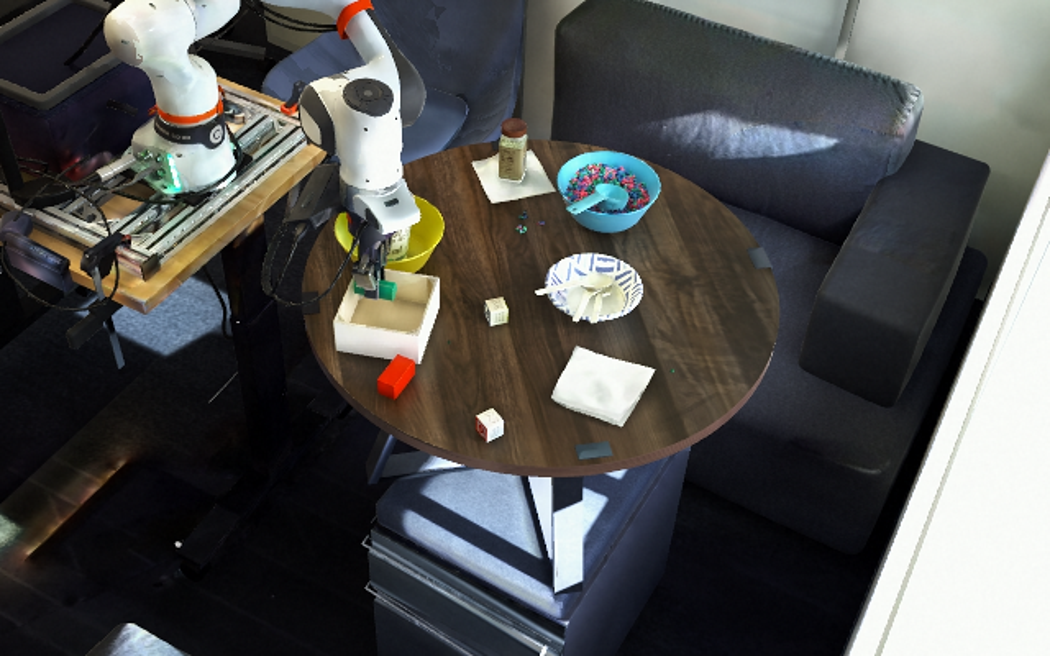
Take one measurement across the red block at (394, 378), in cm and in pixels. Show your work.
Physical size ≈ 6.7 cm
Edge pixels: (381, 395), (409, 359)
Size in the image = √((409 - 381)² + (395 - 359)²) = 46 px
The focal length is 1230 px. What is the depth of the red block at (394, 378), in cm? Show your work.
Distance from the camera = focal length · physical size / size in the image = 1230 · 6.7 / 46 = 179.2 cm
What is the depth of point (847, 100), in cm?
292.3
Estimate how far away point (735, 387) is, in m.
1.851
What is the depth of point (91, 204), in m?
2.298
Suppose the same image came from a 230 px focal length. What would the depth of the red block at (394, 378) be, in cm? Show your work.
Distance from the camera = focal length · physical size / size in the image = 230 · 6.7 / 46 = 33.5 cm
